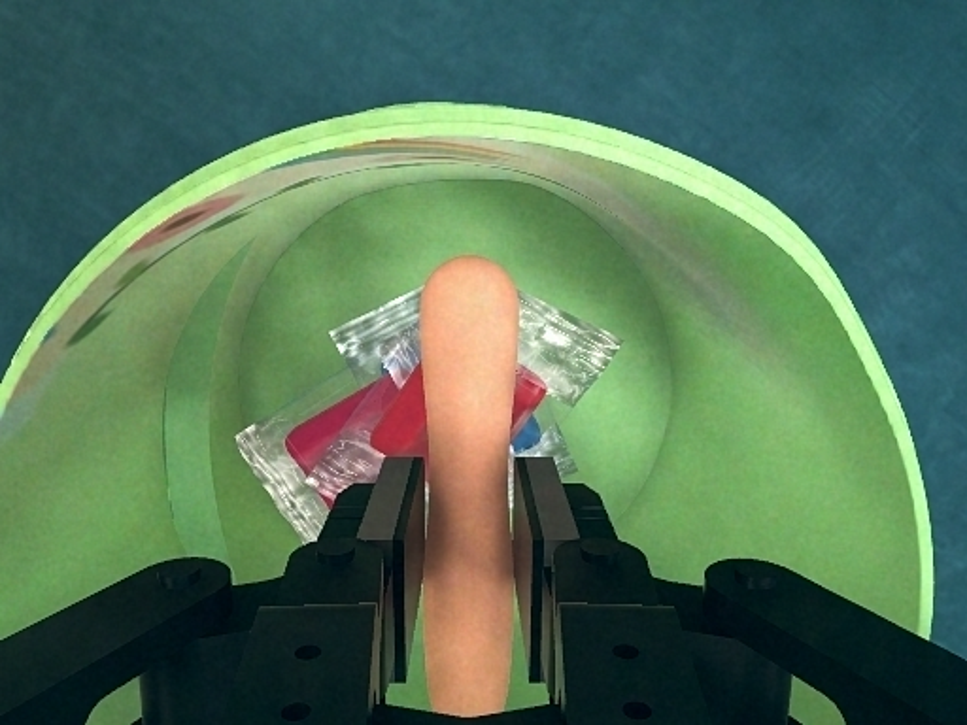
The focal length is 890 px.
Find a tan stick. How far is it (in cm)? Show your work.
Position in the image: (458, 622)
Edge pixels: (429, 486), (508, 486)
Size in the image = 508 − 429 = 79 px
Physical size ≈ 1.3 cm
Distance from the camera = focal length × physical size / size in the image = 890 × 1.3 / 79 = 14.6 cm
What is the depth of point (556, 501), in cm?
13.4
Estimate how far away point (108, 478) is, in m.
0.162
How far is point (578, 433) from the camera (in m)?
0.243
